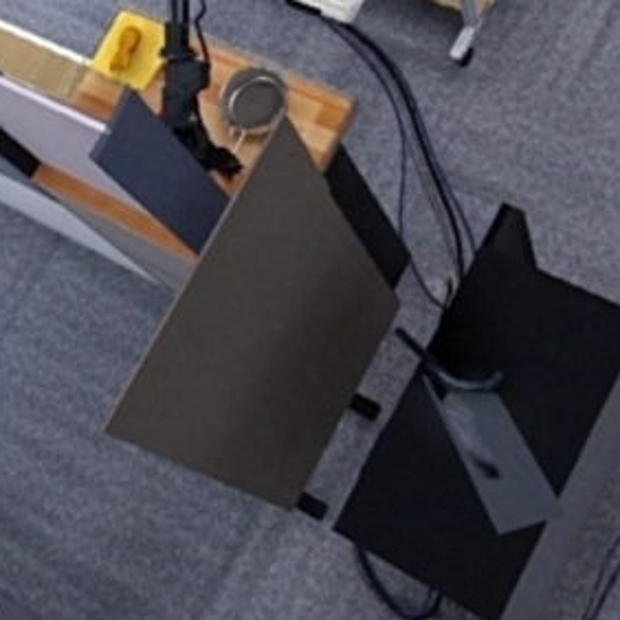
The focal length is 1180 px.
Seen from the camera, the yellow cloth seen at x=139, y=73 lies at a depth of 1.67 meters.
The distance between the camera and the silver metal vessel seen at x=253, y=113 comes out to 1.62 meters.
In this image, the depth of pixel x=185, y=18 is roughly 1.38 meters.
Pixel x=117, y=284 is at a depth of 2.27 meters.
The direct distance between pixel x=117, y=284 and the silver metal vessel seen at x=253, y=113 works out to 0.75 meters.
